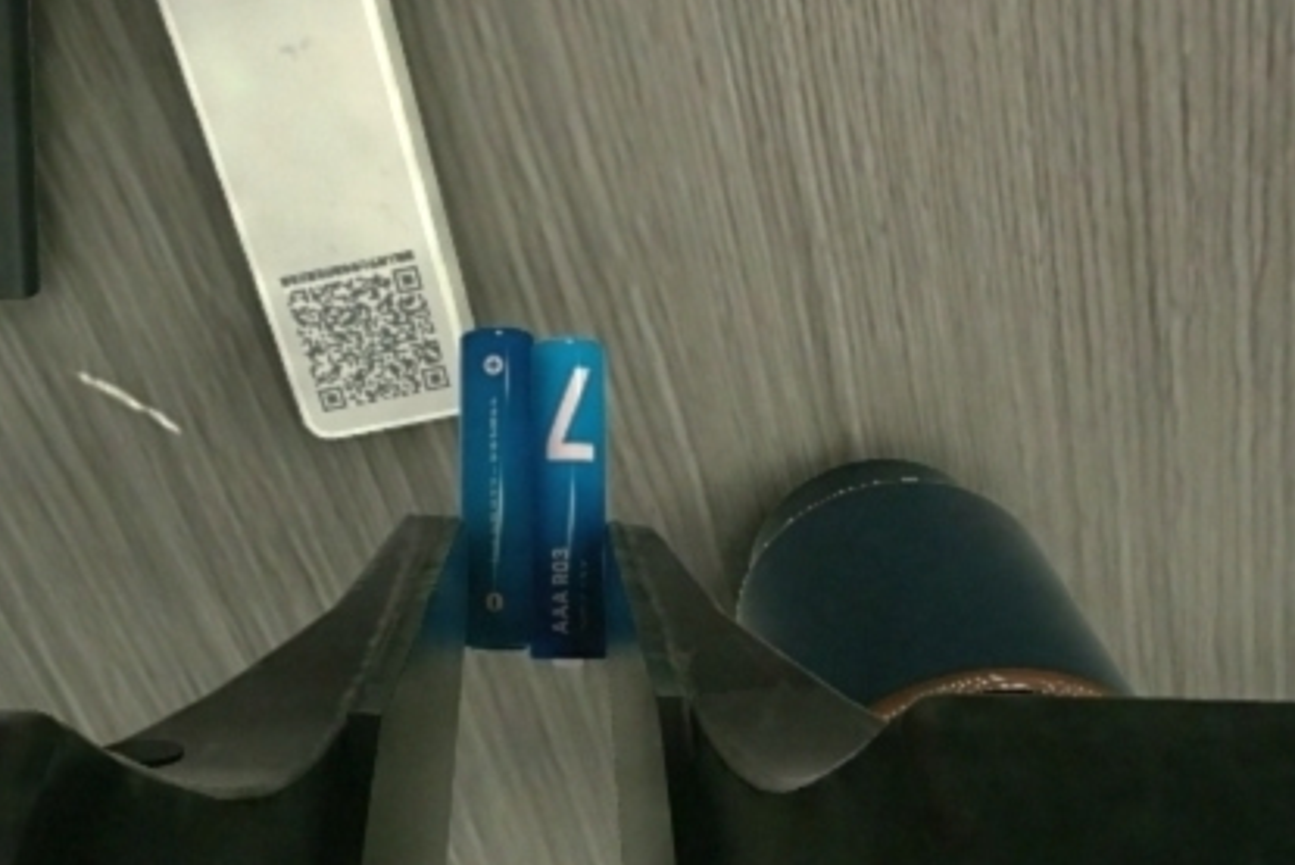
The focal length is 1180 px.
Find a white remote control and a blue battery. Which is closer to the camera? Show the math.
White remote control: pixel (332, 101), depth ≈ 20.1 cm
Blue battery: pixel (507, 516), depth ≈ 15.4 cm
Depths: 15.4 < 20.1
Answer: blue battery
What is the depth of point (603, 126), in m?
0.22
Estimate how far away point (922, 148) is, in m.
0.22
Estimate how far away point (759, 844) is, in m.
0.06
